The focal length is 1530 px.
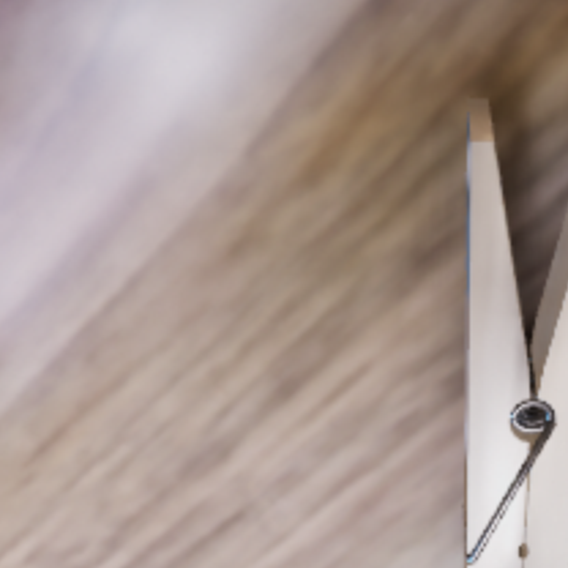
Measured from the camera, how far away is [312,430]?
0.166m

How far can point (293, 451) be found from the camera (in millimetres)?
168

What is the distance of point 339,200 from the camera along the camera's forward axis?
0.152 metres

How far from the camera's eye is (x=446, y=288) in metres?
0.156

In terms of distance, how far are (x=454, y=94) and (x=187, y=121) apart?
26 millimetres

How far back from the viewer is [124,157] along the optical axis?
5.94 inches

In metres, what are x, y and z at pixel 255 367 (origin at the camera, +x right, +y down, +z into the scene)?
(-0.003, 0.009, 0.162)

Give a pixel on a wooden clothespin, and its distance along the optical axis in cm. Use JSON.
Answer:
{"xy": [539, 539], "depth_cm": 15.9}

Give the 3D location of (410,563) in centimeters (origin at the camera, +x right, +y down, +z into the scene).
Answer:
(1.4, 3.2, 17.4)

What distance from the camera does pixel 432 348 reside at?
0.525 feet

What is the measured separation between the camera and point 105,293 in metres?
0.159

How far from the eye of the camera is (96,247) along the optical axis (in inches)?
6.14
